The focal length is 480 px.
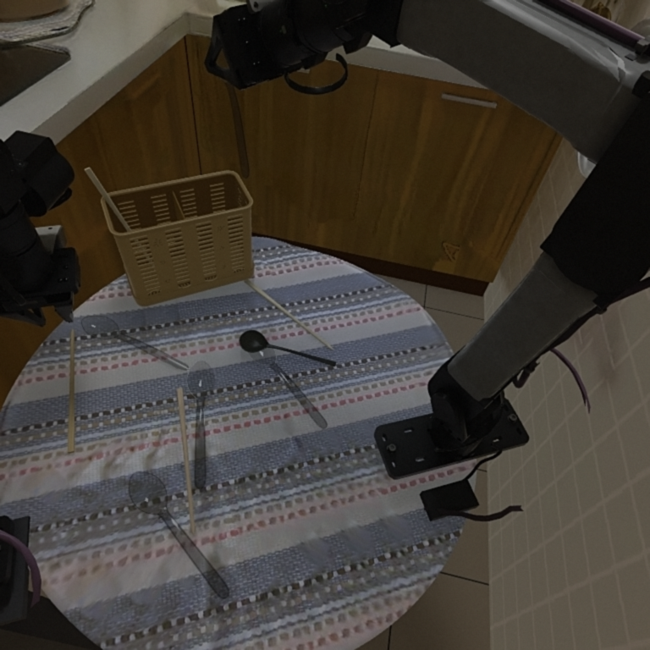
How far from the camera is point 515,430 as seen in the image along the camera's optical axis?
0.636m

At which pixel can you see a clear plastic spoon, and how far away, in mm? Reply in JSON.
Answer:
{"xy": [195, 384], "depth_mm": 670}

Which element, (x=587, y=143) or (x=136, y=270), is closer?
(x=587, y=143)

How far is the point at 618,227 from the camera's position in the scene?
292 millimetres

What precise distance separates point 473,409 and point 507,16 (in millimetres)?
356

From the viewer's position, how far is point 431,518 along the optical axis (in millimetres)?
577

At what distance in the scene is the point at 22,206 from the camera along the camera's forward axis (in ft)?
1.604

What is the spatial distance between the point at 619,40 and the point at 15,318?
64.1 centimetres

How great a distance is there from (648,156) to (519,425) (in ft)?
1.477

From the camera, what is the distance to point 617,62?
0.894 feet

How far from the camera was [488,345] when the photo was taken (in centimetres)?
45.6

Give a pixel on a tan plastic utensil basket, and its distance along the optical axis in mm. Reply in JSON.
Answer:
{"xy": [199, 267], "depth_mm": 732}

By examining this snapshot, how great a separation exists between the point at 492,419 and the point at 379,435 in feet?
0.458

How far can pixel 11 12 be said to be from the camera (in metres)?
1.096

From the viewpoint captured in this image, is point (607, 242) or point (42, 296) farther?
point (42, 296)

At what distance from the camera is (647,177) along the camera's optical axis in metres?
0.267

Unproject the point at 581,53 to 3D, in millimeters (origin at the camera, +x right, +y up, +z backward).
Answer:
(151, 160, -281)

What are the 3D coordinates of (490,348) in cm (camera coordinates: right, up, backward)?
(15.8, -2.2, -45.6)

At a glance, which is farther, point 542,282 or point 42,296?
point 42,296
